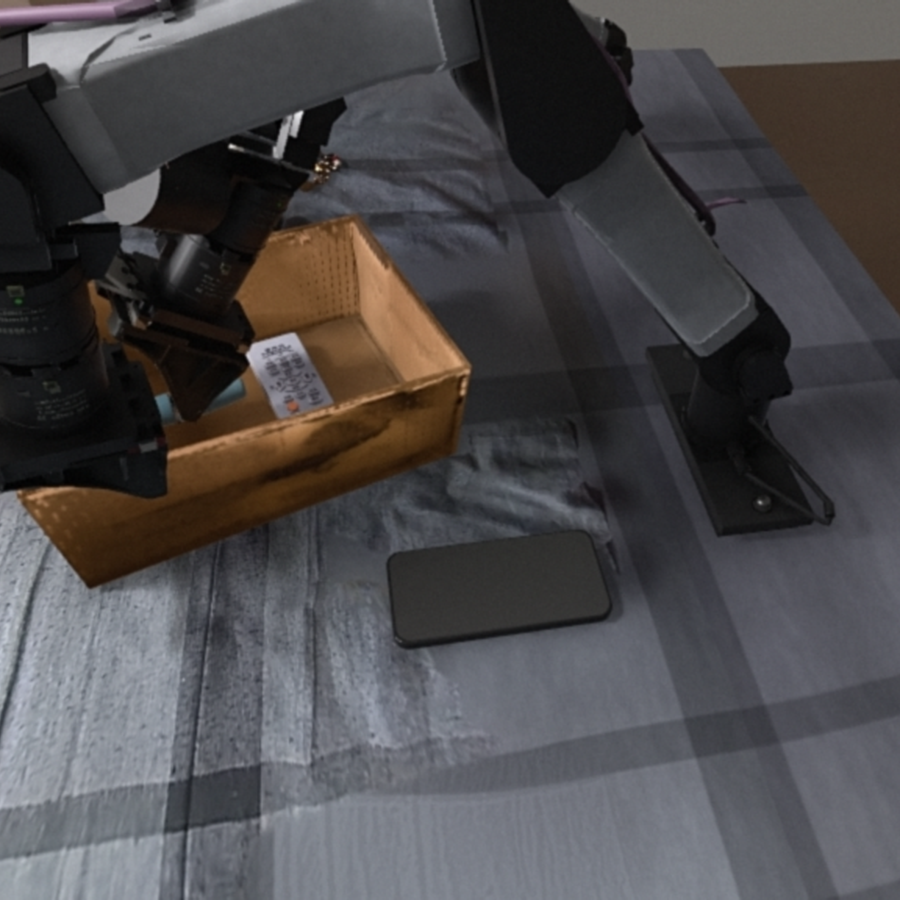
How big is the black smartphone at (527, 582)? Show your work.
Actual span ≈ 15.4 cm
Edges: (389, 602), (602, 572)
Span in the image = √((602 − 389)² + (602 − 572)²) = 215 px
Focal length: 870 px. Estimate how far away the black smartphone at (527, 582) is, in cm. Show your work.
Depth = focal length × actual span ÷ span in the image = 870 × 15.4 ÷ 215 = 62.3 cm
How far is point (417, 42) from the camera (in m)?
0.38
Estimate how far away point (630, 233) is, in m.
0.51
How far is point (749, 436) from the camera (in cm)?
69.2
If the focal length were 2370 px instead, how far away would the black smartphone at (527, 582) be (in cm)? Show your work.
Depth = focal length × actual span ÷ span in the image = 2370 × 15.4 ÷ 215 = 169.8 cm
